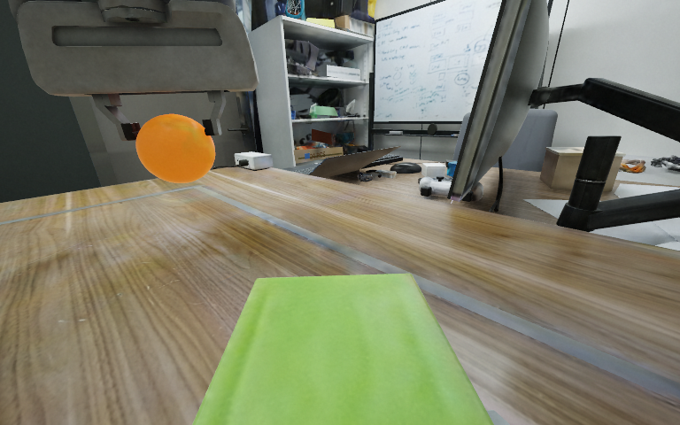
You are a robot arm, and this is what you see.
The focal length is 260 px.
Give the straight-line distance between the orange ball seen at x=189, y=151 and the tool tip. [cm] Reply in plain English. The fingertips are 29 centimetres from the orange ball.
